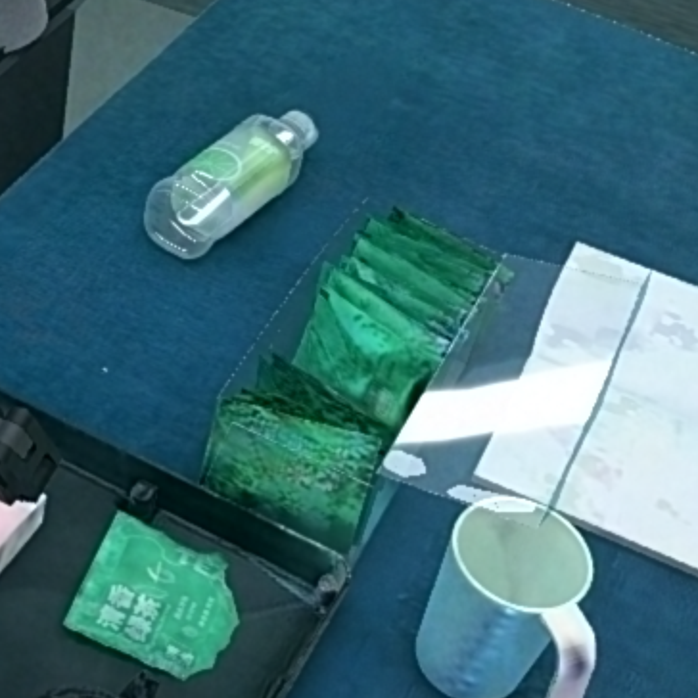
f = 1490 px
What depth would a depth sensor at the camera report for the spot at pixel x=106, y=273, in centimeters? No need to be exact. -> 107 centimetres
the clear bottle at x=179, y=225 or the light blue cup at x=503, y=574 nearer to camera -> the light blue cup
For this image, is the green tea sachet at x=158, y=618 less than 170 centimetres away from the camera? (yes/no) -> yes
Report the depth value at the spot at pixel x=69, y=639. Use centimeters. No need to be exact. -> 84 centimetres
